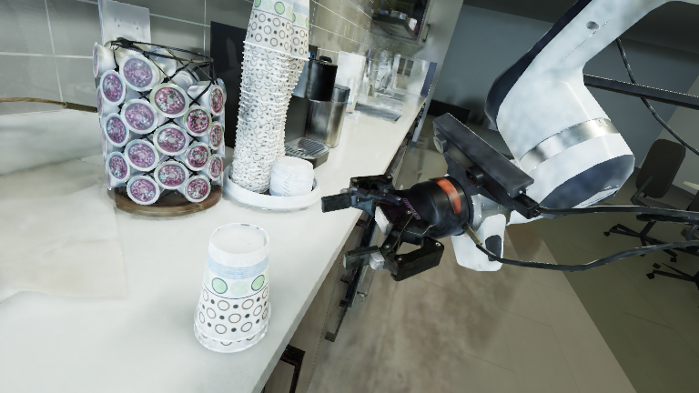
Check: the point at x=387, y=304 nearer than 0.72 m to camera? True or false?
False.

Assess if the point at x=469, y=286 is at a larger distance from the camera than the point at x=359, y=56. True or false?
True.

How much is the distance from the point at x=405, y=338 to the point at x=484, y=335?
0.48 m.

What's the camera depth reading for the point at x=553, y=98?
0.33 m.

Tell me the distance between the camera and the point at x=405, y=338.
1.53 m.

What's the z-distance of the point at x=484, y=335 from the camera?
1.67 m.

